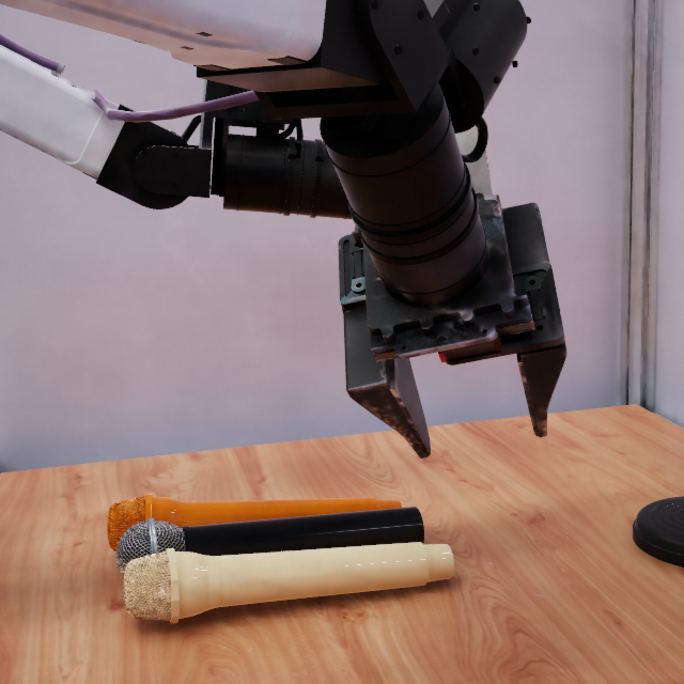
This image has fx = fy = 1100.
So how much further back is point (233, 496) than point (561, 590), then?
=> 0.218 m
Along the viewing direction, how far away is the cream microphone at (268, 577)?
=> 0.765 m
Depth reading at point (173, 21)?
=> 0.369 m
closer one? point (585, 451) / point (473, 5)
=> Point (473, 5)
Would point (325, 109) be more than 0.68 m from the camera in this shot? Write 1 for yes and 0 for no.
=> 0
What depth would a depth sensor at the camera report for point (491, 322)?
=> 0.539 m
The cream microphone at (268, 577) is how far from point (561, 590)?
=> 0.211 m
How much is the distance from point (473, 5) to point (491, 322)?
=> 0.148 m
